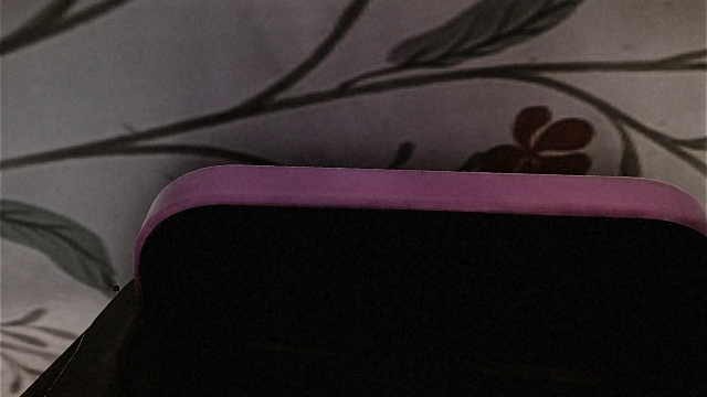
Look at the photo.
Point column 408, row 201 vs point column 504, row 99: is the first one nearer the camera? yes
Is it more than 3 inches from the camera to point column 676, row 20? yes
Work out how far point column 23, row 182 is from the camera's viewpoint. Tell me briefly. The camera depth at point column 23, row 182 is 4.5 inches.
Point column 165, row 238 is how far from the camera? Use a full sentence. The distance between the lens and point column 165, row 238 is 3.7 inches.
